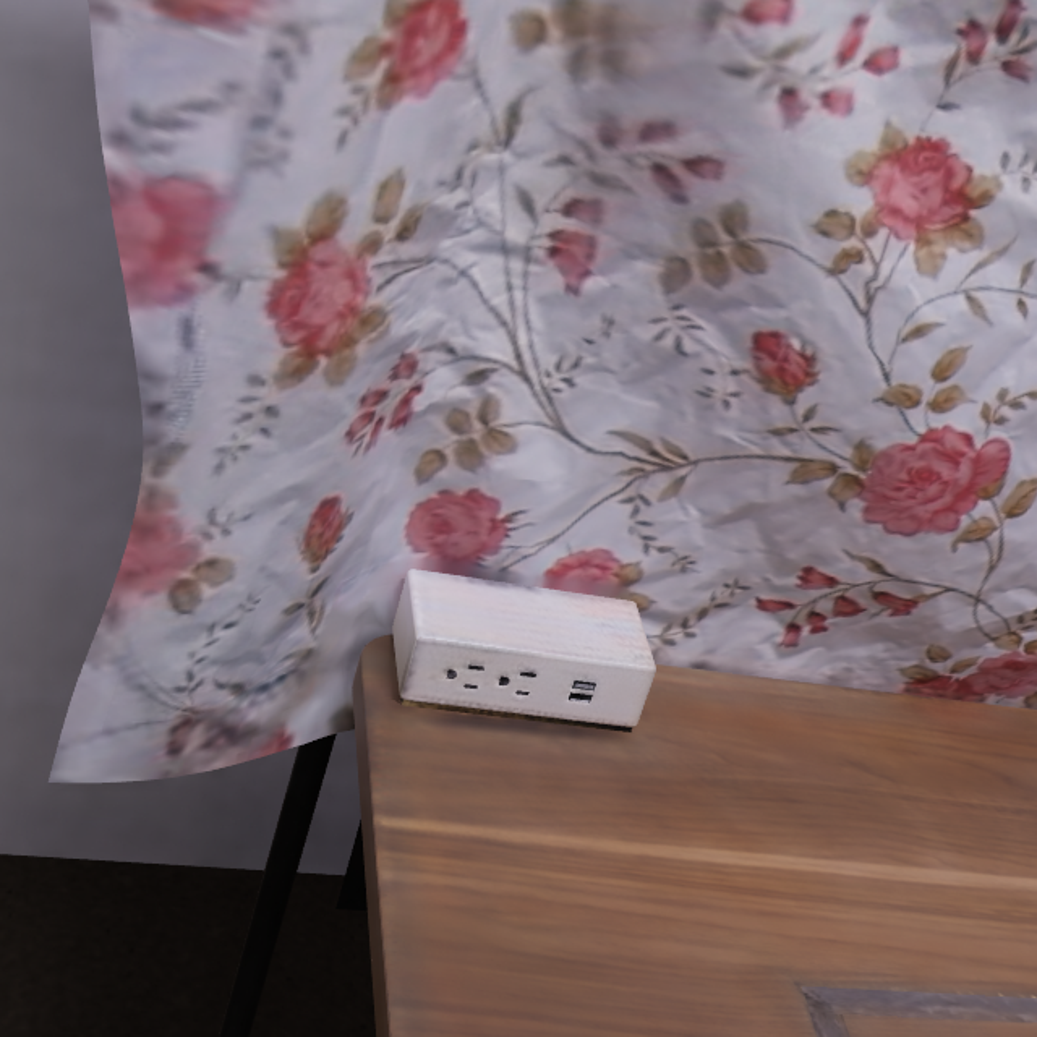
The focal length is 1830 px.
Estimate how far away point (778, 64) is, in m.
0.877
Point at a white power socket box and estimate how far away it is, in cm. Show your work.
Location: (572, 644)
Endpoints: (394, 635), (654, 672)
Apparent span = √((654 − 394)² + (672 − 635)²) = 263 px
Real span ≈ 14.9 cm
Distance = focal length × real span ÷ apparent span = 1830 × 14.9 ÷ 263 = 103.7 cm
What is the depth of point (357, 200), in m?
0.862
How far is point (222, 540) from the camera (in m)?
0.932
